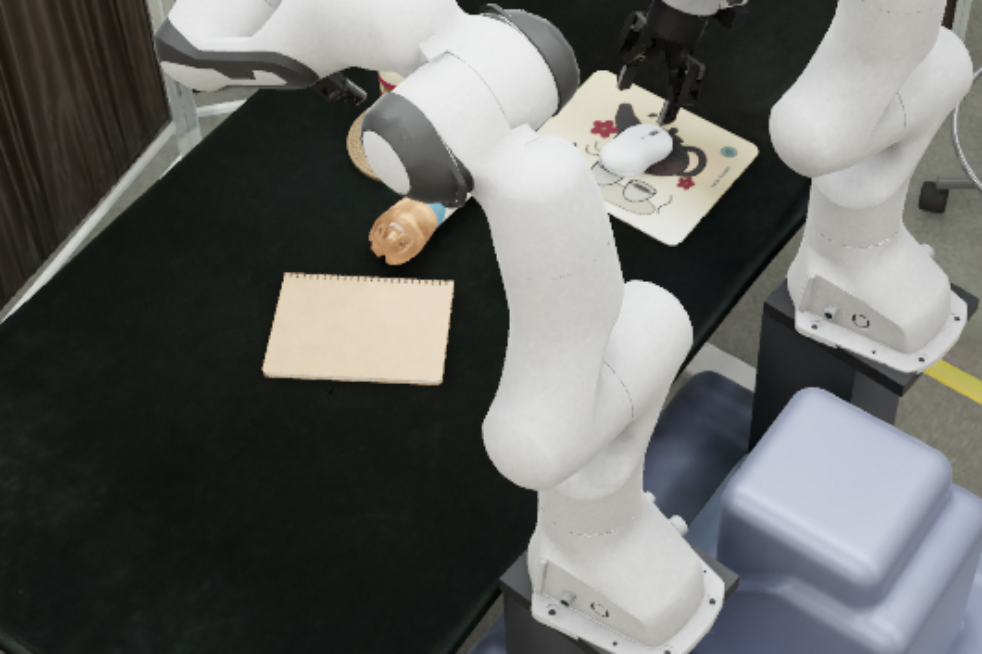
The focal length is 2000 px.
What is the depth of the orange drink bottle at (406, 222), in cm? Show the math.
True span ≈ 6.3 cm
Endpoints: (389, 207), (427, 240)
Span in pixels = √((427 - 389)² + (240 - 207)²) = 50 px
Distance from the camera = focal length × true span / span in pixels = 2000 × 6.3 / 50 = 252.0 cm
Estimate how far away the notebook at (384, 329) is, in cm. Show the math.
True span ≈ 21.8 cm
Endpoints: (272, 324), (448, 333)
Span in pixels = √((448 - 272)² + (333 - 324)²) = 176 px
Distance from the camera = focal length × true span / span in pixels = 2000 × 21.8 / 176 = 247.7 cm
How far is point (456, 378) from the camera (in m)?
2.419
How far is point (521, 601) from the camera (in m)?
2.205
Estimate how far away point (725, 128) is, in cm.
269.3
